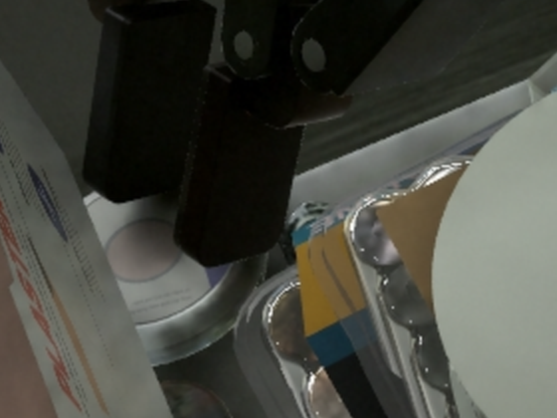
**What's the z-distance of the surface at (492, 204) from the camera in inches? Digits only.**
11.0

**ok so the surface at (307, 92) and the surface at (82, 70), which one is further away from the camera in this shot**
surface at (82, 70)

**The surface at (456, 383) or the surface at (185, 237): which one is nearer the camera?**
surface at (456, 383)

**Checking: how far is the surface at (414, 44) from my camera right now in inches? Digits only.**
13.7

